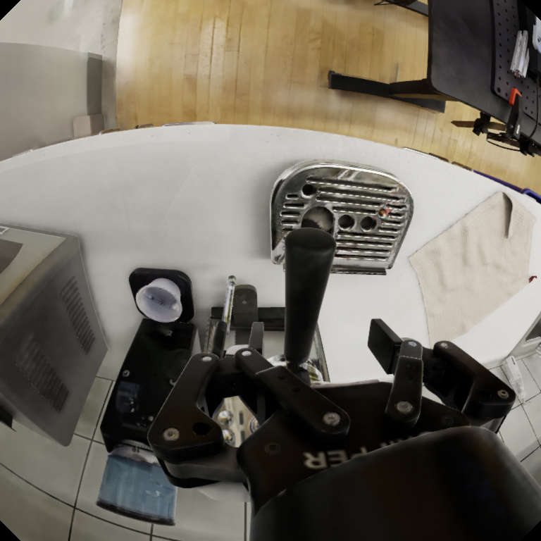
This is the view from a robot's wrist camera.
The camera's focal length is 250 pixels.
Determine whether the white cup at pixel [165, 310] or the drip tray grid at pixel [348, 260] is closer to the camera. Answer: the drip tray grid
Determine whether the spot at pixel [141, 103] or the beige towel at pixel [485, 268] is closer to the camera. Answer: the beige towel at pixel [485, 268]
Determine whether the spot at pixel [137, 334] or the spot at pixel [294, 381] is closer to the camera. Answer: the spot at pixel [294, 381]
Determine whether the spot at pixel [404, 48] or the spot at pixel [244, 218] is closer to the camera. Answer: the spot at pixel [244, 218]
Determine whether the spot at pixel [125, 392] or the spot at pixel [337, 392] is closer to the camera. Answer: the spot at pixel [337, 392]
